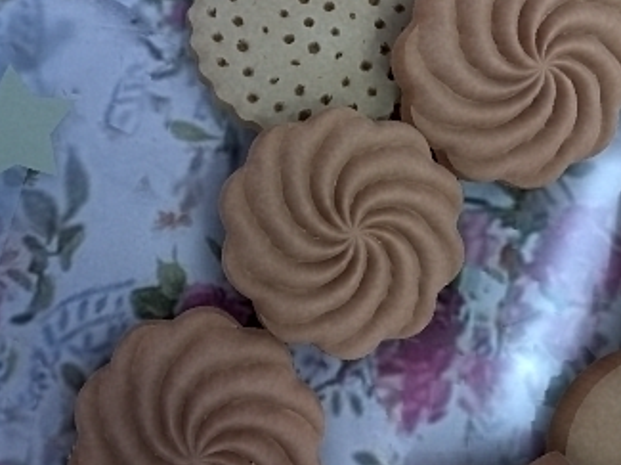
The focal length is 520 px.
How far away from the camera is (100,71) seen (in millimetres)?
94

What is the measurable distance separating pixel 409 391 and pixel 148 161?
0.211 feet

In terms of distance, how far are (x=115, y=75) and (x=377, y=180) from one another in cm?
5.4

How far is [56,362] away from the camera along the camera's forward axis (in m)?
0.09

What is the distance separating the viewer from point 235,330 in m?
0.09

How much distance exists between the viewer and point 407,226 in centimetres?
9.0

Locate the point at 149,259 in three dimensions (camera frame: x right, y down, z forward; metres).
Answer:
(-0.032, 0.004, 0.095)

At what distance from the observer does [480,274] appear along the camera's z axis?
106 millimetres

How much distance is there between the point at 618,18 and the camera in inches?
3.70

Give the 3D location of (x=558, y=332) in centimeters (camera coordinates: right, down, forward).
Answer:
(4.4, 1.7, 10.8)

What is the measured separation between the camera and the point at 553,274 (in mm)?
108

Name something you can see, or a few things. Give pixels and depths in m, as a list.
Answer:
- small swirl cookie [169,416]: 0.084 m
- brown swirl cookie [524,29]: 0.090 m

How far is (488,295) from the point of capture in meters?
0.11
